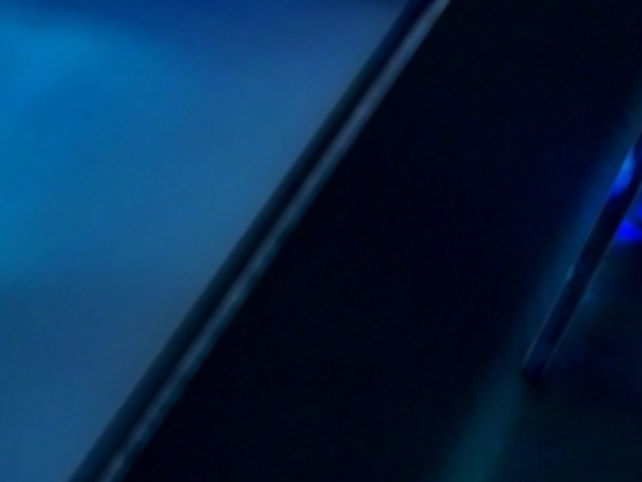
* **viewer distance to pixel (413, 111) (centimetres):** 158
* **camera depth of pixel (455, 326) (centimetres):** 143
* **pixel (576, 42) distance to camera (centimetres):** 169
